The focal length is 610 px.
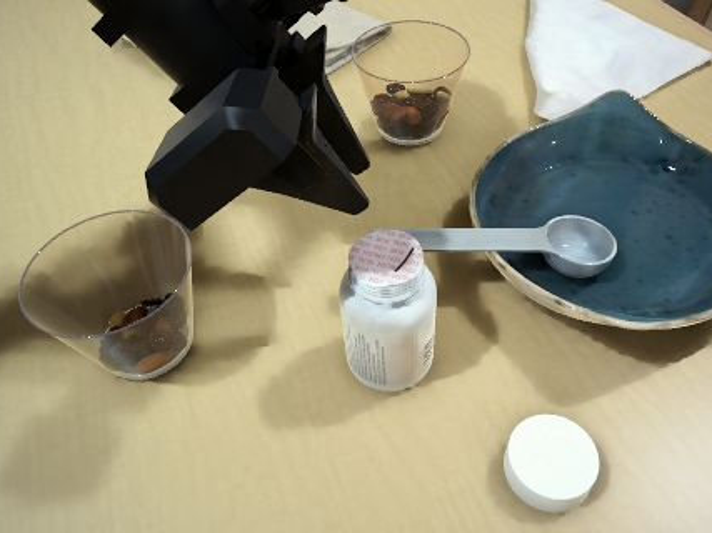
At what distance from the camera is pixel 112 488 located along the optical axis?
0.316m

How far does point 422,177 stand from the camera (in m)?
0.461

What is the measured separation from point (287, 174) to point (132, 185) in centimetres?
22.7

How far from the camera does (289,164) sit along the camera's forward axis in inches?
11.50

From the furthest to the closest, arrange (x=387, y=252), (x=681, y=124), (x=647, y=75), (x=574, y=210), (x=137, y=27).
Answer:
1. (x=647, y=75)
2. (x=681, y=124)
3. (x=574, y=210)
4. (x=387, y=252)
5. (x=137, y=27)

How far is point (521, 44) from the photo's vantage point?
0.580m

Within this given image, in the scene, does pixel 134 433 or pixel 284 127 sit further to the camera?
pixel 134 433

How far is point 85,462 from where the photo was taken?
0.327m

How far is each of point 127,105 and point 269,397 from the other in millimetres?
334

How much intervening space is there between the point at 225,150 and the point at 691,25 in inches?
22.05

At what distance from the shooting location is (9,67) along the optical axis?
0.603 metres

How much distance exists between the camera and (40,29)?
652 millimetres

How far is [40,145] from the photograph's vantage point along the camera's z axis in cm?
51.5

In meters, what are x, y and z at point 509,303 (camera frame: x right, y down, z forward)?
(0.096, 0.023, 0.377)

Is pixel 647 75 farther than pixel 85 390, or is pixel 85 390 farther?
pixel 647 75

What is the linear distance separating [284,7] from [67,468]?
25.6cm

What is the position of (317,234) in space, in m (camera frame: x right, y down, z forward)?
(-0.027, -0.023, 0.428)
